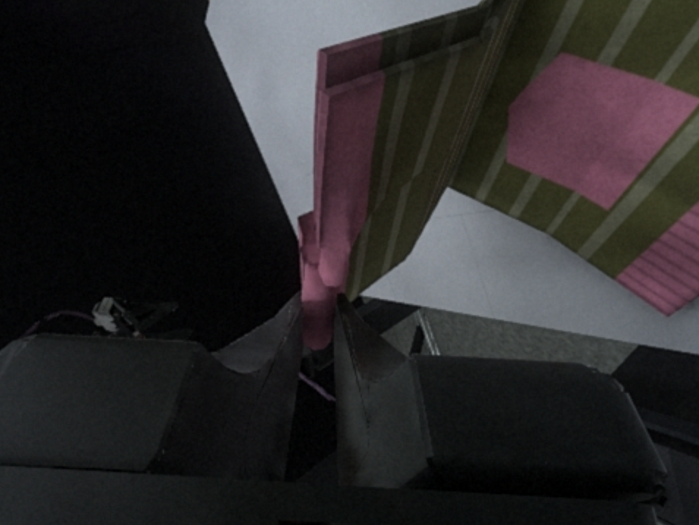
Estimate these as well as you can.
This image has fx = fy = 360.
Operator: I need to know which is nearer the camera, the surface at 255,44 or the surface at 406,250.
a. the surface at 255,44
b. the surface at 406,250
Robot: b
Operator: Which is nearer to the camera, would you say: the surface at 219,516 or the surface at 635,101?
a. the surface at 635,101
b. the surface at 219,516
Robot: b
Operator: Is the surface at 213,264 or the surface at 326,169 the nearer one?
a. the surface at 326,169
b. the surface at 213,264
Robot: a
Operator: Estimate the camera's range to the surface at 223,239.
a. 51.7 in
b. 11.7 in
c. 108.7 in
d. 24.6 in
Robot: a
